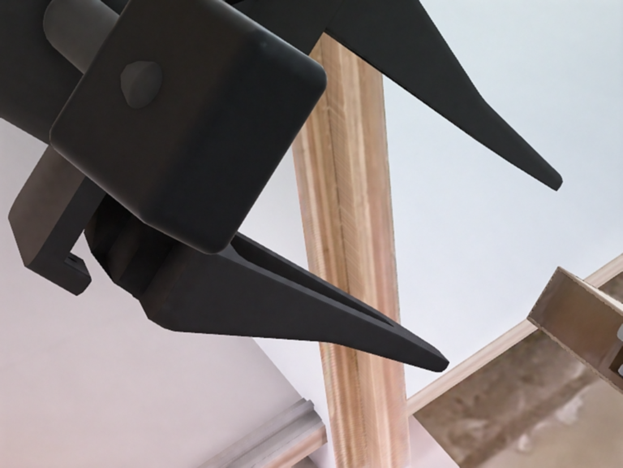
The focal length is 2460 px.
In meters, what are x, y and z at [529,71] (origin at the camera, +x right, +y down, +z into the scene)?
(0.103, -0.077, 1.168)

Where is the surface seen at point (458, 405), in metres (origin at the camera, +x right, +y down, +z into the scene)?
(0.069, 0.081, 1.162)

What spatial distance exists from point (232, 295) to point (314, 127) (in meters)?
0.353

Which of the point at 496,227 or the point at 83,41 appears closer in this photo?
the point at 83,41

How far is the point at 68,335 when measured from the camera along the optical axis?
110.7 cm

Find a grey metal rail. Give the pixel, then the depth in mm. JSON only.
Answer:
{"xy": [255, 442], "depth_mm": 1063}

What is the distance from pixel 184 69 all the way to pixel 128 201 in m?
0.027

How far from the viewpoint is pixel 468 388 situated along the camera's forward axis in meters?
1.167

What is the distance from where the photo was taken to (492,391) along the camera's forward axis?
116.5 cm

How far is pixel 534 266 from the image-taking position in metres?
1.110

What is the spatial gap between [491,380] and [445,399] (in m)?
0.024

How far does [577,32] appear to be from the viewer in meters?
1.178

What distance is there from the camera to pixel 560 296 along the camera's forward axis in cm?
59.7

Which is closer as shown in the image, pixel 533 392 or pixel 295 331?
pixel 295 331

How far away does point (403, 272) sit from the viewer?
1.113m

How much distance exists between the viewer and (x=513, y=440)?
115.0 cm

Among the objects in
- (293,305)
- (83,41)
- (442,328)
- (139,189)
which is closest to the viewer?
(139,189)

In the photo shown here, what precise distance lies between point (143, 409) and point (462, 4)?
262 millimetres
